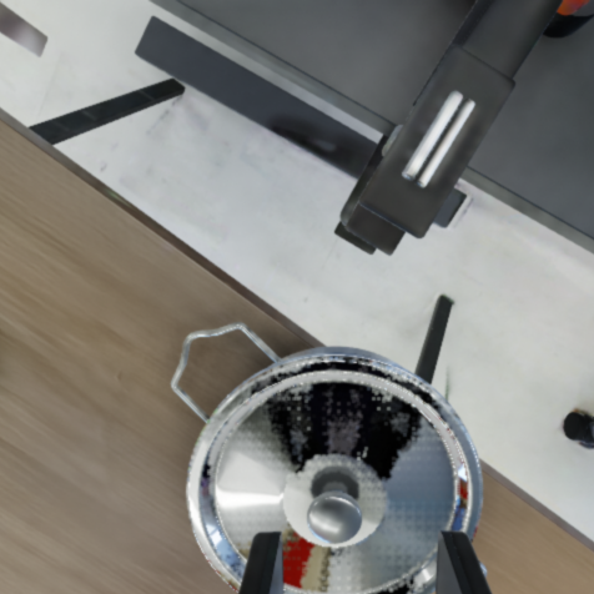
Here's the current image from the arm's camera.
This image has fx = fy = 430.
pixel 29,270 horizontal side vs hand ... left
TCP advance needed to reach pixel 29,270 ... 63 mm
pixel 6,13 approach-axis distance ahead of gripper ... 203 mm
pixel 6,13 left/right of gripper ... left
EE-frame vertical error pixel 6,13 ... 223 mm up
